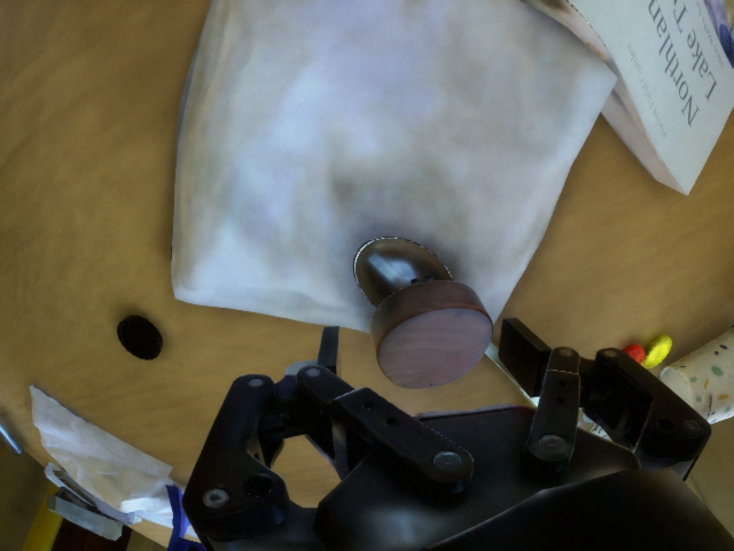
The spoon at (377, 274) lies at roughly 15.7 cm from the camera.
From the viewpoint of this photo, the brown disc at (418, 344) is 15.1 cm away.
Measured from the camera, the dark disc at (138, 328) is 17.5 cm away.
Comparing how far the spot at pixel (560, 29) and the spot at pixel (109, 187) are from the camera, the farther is the spot at pixel (109, 187).
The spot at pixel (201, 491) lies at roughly 6.0 cm from the camera.
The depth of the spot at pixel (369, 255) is 14.8 cm.
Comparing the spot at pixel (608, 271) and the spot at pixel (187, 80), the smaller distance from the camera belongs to the spot at pixel (187, 80).
